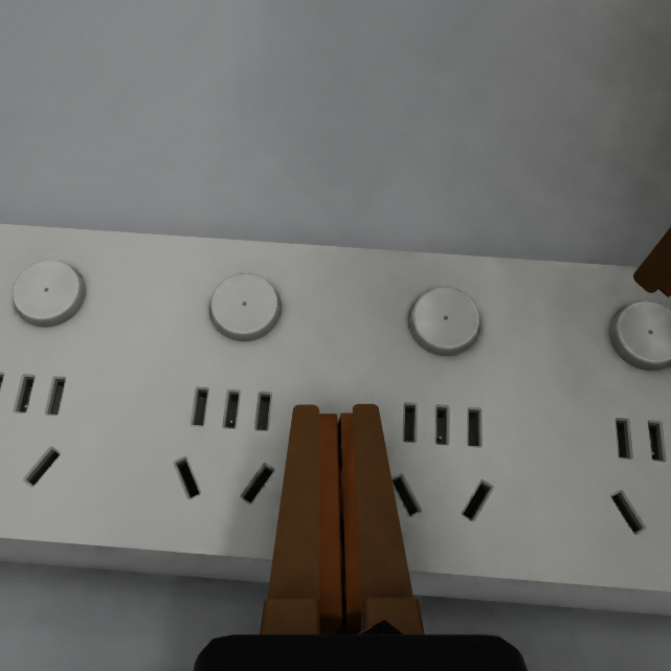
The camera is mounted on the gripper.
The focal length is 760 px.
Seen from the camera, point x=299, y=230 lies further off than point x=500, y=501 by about 6 cm.
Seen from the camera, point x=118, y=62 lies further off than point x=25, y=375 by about 7 cm.
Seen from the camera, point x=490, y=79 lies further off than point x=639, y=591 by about 8 cm.
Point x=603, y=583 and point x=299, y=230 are 11 cm apart.
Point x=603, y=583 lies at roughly 14 cm from the camera.
